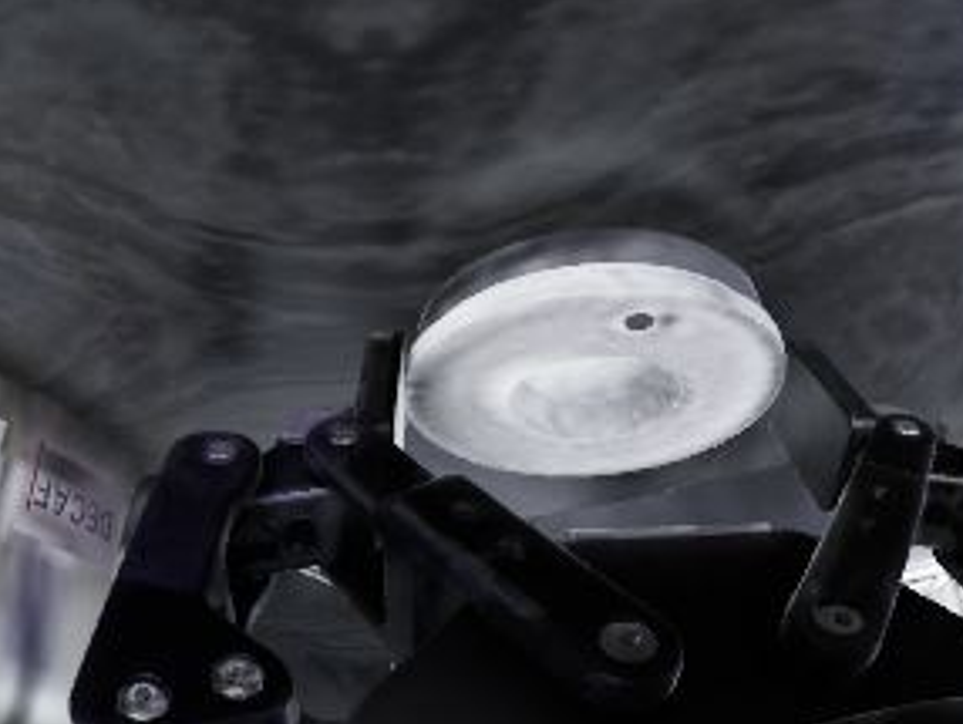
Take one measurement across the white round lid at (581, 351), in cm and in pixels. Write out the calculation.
Actual size ≈ 7.3 cm
Edge pixels: (410, 351), (784, 351)
Size in pixels = 784 − 410 = 374 px
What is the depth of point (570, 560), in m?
0.09
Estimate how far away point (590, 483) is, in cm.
24.9
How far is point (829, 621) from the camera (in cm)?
7.4
